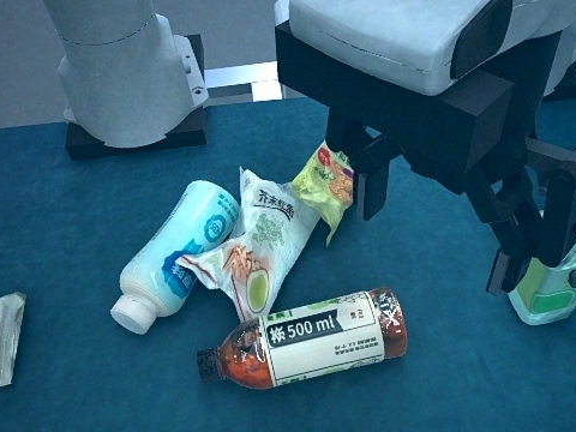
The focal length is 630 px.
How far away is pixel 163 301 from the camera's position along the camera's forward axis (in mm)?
616

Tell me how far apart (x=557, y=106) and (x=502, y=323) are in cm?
34.3

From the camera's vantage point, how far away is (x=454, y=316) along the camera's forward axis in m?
0.629

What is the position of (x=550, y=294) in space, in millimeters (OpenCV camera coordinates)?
(241, 72, 566)

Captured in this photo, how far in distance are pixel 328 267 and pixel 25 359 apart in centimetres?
31.9

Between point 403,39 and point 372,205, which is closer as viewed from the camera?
point 403,39

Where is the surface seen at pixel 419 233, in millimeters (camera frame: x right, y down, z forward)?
(147, 20, 697)

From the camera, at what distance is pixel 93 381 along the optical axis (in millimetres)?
620

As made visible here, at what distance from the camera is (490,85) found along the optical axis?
213 millimetres

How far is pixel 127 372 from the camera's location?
24.50 inches

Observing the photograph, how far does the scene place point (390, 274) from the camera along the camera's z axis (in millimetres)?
667

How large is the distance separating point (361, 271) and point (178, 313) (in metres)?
0.198

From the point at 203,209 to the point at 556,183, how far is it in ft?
1.449

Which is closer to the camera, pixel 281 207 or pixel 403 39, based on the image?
pixel 403 39

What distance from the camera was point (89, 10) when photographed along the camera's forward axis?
2.155 feet

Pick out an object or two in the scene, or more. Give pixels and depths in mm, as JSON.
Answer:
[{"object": "tea drink bottle", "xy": [357, 341], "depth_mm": 558}, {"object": "white snack bag", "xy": [274, 241], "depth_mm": 653}]

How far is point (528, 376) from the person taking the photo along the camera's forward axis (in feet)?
1.911

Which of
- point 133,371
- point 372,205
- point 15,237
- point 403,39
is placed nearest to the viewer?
point 403,39
